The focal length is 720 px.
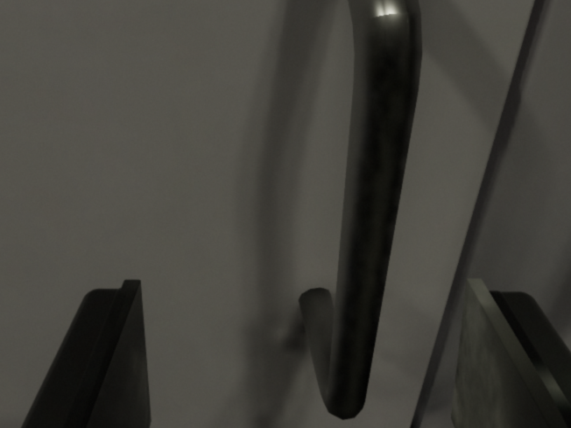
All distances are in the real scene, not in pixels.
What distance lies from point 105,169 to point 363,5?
66 mm

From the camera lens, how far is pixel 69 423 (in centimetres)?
6.4

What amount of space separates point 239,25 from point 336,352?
5.9 cm

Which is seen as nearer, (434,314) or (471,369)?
(471,369)

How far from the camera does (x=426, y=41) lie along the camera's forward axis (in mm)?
120

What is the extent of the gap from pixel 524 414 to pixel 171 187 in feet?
0.27

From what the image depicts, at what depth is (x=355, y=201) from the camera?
97mm

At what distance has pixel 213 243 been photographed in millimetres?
149

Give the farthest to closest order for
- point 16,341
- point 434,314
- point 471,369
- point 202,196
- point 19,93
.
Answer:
point 434,314
point 16,341
point 202,196
point 19,93
point 471,369

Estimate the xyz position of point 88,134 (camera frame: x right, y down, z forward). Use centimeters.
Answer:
(-3.4, -1.4, 12.2)

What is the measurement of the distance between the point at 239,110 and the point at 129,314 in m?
0.05

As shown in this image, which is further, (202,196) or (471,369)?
(202,196)

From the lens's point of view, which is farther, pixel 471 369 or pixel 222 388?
pixel 222 388

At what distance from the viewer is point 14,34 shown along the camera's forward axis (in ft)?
0.34

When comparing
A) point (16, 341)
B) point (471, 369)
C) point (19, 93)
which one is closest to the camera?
point (471, 369)

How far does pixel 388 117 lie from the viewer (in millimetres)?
85

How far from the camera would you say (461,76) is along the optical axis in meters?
0.13

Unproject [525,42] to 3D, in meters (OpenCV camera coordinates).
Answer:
(0.043, -0.031, 0.129)

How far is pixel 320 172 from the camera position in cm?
13.9

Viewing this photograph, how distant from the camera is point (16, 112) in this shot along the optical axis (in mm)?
116

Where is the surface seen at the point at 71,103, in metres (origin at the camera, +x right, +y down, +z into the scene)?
(-0.035, -0.018, 0.116)

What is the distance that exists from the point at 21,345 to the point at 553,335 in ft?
0.41

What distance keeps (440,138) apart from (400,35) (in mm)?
62
